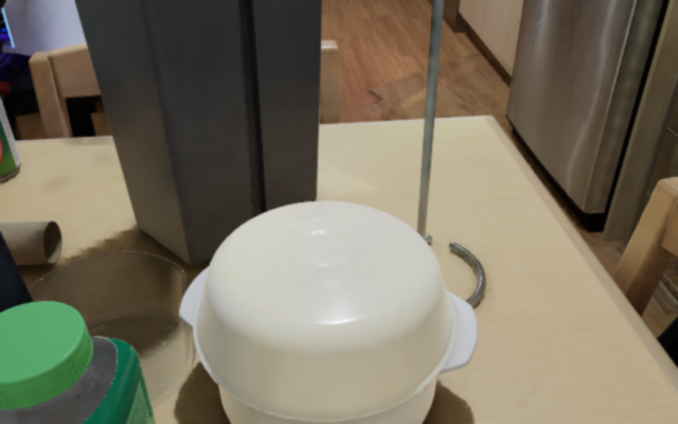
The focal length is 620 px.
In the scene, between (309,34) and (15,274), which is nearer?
(15,274)

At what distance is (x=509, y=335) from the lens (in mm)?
583

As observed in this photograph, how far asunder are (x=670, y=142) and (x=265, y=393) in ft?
5.757

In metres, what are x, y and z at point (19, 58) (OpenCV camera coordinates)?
(-0.634, -0.304, 1.239)

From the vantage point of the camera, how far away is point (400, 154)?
0.873 meters

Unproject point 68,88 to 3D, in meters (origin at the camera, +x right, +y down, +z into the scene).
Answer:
(-0.414, -0.189, 0.956)

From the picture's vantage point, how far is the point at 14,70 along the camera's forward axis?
1.208 metres

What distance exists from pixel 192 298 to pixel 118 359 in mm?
162

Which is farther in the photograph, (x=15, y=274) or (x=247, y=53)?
(x=247, y=53)

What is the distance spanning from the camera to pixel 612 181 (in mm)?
1928

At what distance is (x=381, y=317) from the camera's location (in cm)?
40.6

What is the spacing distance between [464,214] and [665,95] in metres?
1.271

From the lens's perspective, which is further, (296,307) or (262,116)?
(262,116)

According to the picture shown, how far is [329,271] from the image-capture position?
43.3 centimetres

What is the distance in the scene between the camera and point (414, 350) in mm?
418

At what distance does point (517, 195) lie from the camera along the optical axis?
30.85 inches

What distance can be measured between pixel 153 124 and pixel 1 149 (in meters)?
0.333
